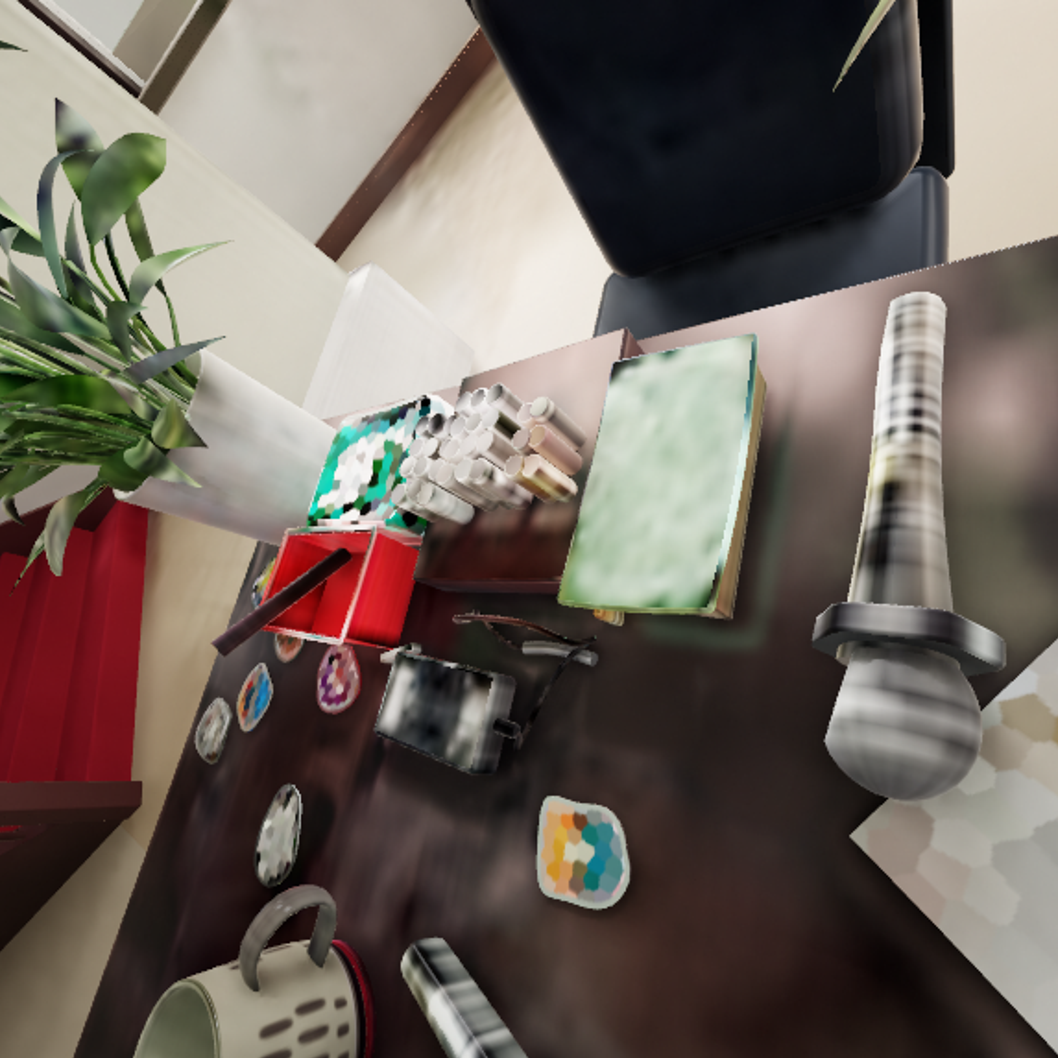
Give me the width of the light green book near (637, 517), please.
About 92 mm across.
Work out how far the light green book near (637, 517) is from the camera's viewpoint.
Close to 290 mm.
